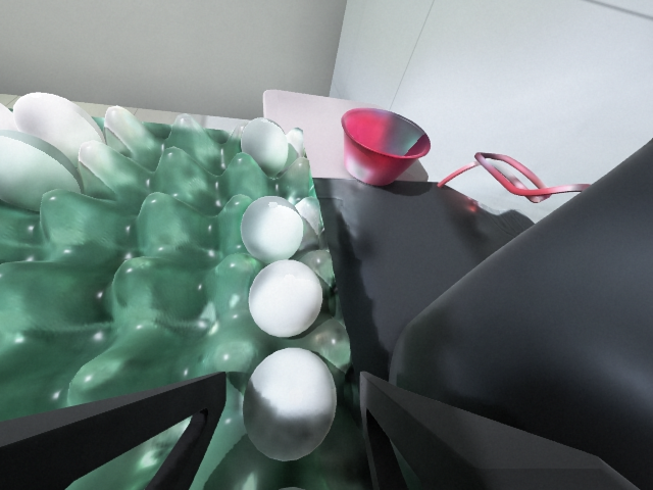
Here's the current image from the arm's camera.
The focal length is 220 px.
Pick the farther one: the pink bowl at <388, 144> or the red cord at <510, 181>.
the pink bowl
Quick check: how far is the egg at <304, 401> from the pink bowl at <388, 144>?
approx. 41.6 centimetres
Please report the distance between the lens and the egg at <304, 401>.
approx. 8.5 centimetres
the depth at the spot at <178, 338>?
approx. 12.9 centimetres
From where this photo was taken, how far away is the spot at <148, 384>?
approx. 10.2 centimetres
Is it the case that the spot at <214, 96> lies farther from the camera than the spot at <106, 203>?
yep
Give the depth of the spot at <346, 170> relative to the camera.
approx. 38.0 centimetres
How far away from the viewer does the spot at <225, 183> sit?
approx. 19.1 centimetres
